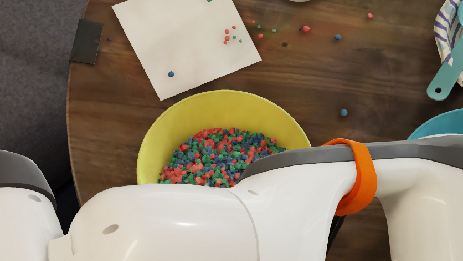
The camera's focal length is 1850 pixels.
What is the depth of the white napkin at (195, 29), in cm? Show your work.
Real span ≈ 11.9 cm
Opposite edges: (136, 54), (237, 12)
Apparent span = sqrt((237 - 136)^2 + (54 - 12)^2) = 109 px
Depth = focal length * real span / apparent span = 1850 * 11.9 / 109 = 202.0 cm
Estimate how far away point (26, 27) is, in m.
2.72
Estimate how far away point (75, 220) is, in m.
1.27
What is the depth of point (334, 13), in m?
1.98
